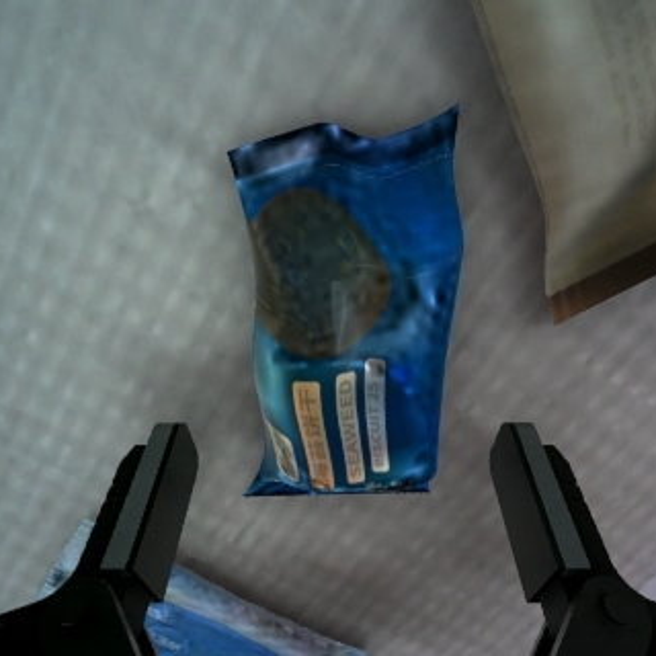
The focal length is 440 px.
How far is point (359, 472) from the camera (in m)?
0.120
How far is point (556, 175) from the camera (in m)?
0.100
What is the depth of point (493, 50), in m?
0.097
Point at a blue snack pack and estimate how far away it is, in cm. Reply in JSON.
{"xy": [370, 380], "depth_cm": 11.0}
